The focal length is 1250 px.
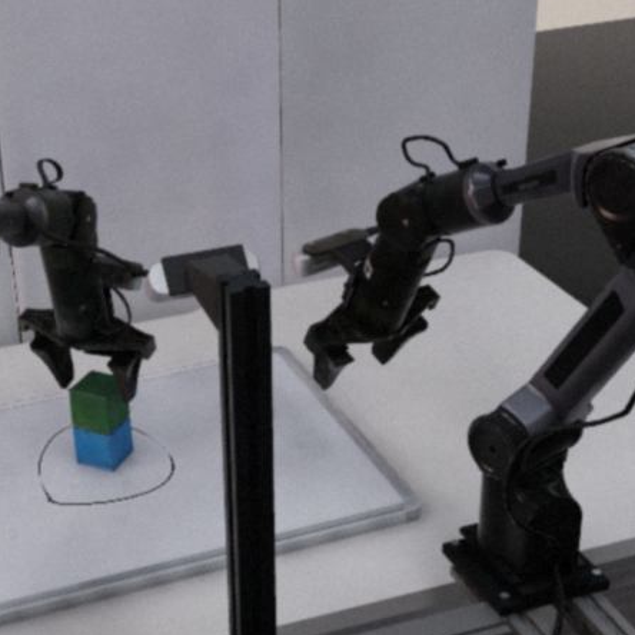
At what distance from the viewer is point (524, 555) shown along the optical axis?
3.812ft

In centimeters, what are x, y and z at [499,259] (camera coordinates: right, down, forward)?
(28.1, -9.1, 198.7)

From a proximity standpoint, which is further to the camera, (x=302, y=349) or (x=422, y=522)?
(x=302, y=349)

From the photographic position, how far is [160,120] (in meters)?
1.71

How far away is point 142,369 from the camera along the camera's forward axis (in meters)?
1.67

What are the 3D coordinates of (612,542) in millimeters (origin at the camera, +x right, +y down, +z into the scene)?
(306, 235, 1364)

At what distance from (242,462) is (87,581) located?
1.389ft

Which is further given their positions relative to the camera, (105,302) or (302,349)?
(302,349)

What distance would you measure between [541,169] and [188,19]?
0.76m

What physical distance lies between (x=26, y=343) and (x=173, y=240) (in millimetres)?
260

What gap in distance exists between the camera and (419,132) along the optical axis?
1883 mm

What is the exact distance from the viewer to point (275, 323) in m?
1.79

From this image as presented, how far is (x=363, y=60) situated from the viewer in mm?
1795

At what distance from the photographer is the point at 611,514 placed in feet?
4.62

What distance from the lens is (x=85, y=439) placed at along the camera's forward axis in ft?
4.65

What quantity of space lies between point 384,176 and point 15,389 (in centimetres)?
64.4

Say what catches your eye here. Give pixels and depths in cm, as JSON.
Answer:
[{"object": "green cube", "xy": [96, 406], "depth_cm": 138.9}]
